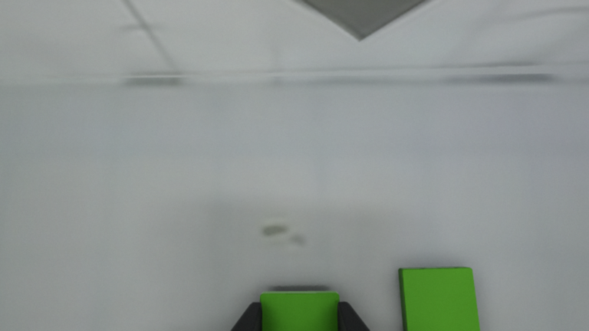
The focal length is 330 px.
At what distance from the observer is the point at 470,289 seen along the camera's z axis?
0.115 m

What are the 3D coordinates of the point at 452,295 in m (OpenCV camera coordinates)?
(0.055, 0.045, 0.114)

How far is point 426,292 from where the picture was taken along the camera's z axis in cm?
11.4

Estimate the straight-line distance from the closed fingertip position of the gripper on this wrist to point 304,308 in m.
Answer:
0.004

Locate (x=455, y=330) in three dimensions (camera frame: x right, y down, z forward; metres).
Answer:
(0.054, 0.056, 0.112)

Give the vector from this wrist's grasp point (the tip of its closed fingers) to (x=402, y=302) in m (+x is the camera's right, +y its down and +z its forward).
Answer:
(0.036, 0.001, 0.013)

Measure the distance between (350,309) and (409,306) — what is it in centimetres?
3.2

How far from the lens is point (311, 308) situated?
0.102 metres

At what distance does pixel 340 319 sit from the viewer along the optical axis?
0.311ft

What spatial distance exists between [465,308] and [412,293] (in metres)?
0.018

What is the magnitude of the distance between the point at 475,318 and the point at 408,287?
0.024 meters

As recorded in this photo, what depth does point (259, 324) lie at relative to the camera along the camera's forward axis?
3.74 inches

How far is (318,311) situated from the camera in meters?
0.102

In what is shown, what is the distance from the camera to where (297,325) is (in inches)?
3.99

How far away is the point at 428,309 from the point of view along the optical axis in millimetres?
113

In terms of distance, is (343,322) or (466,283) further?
(466,283)

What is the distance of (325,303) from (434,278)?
0.041 metres

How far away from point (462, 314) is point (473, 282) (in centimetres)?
1.2

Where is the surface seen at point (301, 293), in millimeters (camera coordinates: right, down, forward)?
(2, 40, 103)

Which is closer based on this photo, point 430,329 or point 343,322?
point 343,322

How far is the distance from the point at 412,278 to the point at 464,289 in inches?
0.70

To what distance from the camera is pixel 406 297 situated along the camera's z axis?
0.374 ft
